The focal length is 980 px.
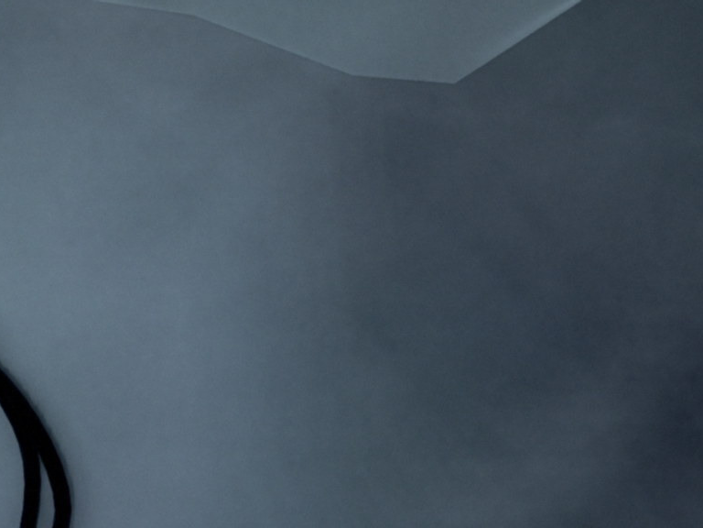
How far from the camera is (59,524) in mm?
156

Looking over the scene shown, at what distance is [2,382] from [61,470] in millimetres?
18

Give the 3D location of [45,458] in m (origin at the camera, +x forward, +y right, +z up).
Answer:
(0.158, -0.050, -0.032)

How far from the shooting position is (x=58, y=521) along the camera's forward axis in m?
0.156

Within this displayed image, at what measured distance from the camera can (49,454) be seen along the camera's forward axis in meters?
0.158

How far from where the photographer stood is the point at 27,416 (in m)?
0.160

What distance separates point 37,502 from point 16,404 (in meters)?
0.017

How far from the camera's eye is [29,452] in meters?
0.160

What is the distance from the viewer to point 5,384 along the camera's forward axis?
162mm

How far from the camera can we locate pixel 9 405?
6.34 inches

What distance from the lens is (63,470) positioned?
0.159m

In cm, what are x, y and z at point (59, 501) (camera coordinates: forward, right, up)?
(15.7, -4.7, -3.8)
